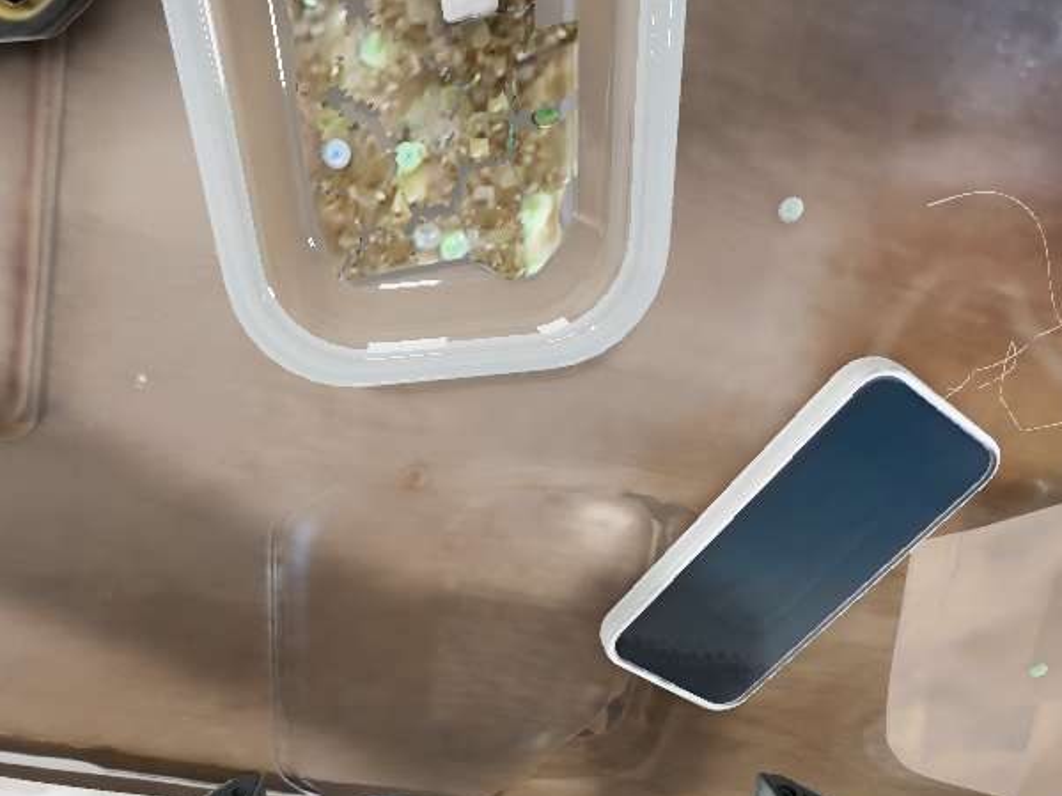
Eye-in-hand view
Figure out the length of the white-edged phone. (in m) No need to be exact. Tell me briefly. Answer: It's about 0.16 metres long.
